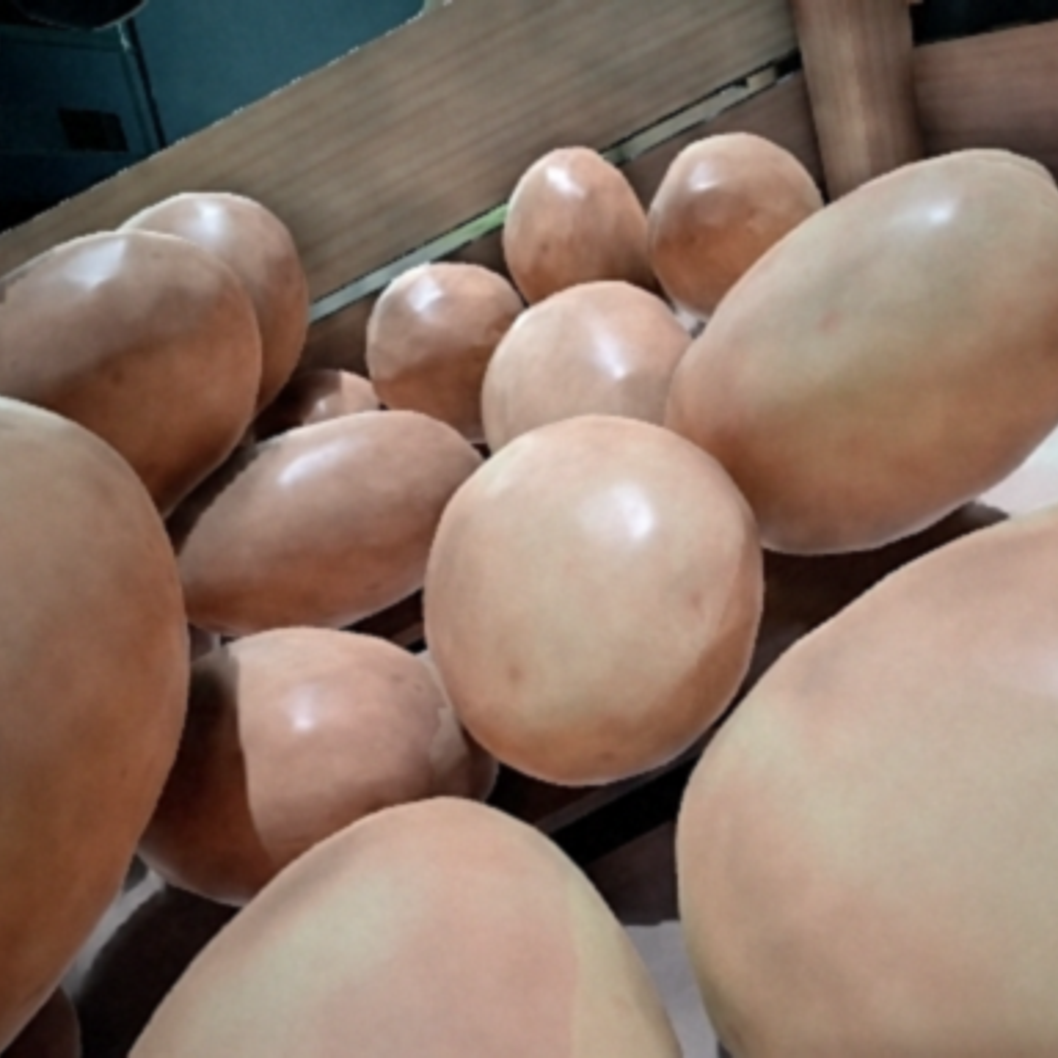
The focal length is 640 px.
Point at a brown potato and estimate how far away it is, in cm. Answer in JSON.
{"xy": [907, 406], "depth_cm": 8.2}
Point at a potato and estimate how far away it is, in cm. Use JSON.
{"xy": [588, 679], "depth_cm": 7.8}
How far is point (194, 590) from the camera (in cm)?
14.3
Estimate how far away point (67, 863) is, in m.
0.068
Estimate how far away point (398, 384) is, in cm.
19.9
